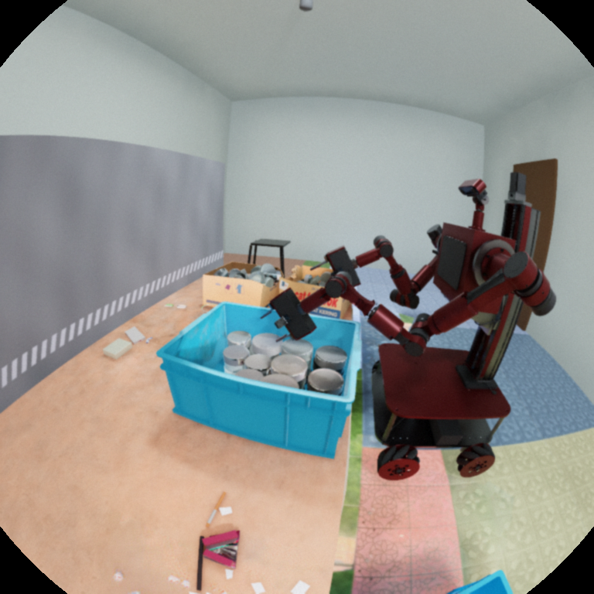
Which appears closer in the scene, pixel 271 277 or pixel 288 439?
pixel 288 439

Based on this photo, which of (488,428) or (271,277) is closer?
(488,428)

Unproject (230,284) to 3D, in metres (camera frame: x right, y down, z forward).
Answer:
(-0.387, -0.074, 1.459)

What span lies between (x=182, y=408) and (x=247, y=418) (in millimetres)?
244

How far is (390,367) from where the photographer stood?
43.00 inches

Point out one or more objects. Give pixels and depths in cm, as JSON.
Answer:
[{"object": "cream rectangular block", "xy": [121, 349], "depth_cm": 97.0}, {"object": "round cap", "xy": [287, 366], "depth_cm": 78.1}]

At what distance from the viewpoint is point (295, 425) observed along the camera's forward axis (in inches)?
24.37

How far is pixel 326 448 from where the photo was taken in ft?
2.07

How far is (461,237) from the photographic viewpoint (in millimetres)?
764

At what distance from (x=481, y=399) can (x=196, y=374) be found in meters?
1.10

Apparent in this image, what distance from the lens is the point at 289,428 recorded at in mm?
629

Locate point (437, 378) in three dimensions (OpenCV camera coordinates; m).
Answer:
(0.632, 0.367, 1.006)

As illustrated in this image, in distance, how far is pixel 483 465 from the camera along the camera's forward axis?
738 millimetres

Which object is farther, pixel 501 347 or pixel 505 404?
pixel 501 347

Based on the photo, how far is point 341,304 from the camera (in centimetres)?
141.1

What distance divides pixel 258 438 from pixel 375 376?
83.8cm

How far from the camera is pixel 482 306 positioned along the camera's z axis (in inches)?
22.18

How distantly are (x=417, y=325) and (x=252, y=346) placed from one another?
0.58 meters
